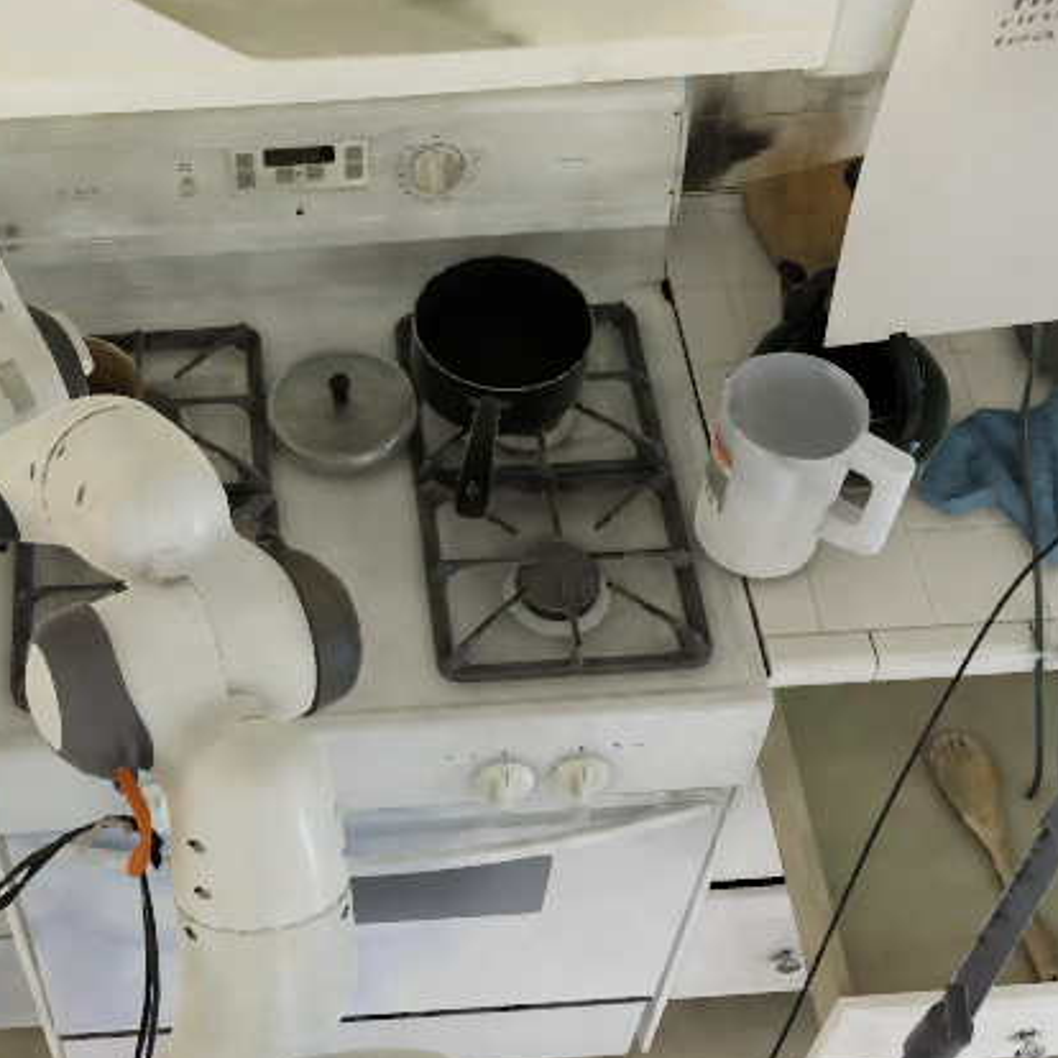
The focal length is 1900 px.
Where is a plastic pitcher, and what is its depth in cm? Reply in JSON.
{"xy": [755, 502], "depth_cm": 175.3}
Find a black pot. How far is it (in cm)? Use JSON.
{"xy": [468, 348], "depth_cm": 200.2}
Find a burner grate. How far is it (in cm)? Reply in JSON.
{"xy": [456, 670], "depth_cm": 179.0}
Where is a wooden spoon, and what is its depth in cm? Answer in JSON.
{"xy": [964, 785], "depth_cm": 190.4}
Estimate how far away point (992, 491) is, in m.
1.893
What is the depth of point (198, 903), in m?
1.136
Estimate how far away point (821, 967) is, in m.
1.753
